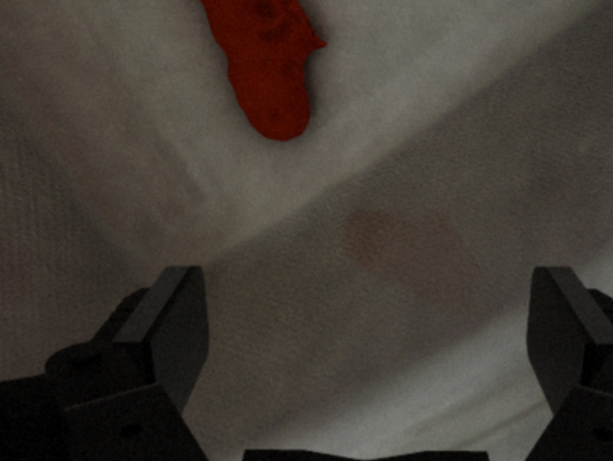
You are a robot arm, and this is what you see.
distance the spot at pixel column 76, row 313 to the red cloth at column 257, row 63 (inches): 6.1
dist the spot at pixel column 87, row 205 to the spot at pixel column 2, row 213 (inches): 2.4
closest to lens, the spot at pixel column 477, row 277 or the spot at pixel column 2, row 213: spot at pixel column 477, row 277
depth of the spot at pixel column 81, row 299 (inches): 13.3
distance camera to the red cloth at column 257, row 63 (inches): 14.5
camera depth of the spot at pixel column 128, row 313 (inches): 5.4
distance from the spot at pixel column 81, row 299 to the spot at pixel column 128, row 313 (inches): 8.5
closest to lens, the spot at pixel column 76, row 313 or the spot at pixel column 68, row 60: spot at pixel column 76, row 313
